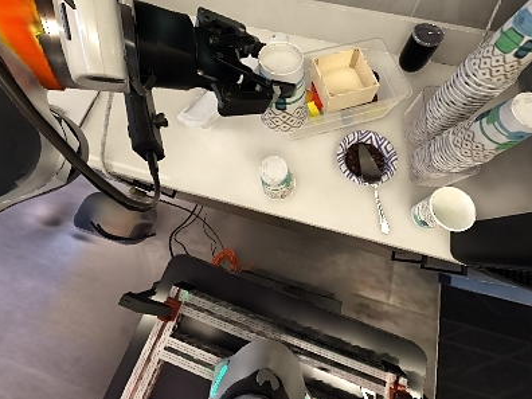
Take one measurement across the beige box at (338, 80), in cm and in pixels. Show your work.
Actual size ≈ 14.8 cm
Edges: (314, 87), (372, 71)
Size in the image = √((372 − 314)² + (87 − 71)²) = 60 px
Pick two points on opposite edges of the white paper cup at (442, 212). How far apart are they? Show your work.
Actual size ≈ 8.6 cm
Edges: (442, 187), (442, 228)
Size in the image = 228 − 187 = 41 px
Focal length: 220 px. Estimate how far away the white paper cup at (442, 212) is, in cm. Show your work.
Depth = focal length × actual size ÷ size in the image = 220 × 8.6 ÷ 41 = 46.1 cm
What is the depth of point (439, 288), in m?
1.26
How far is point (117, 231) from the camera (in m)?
1.18
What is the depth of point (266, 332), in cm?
44.1
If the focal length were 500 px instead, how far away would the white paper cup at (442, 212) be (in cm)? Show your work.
Depth = focal length × actual size ÷ size in the image = 500 × 8.6 ÷ 41 = 104.9 cm
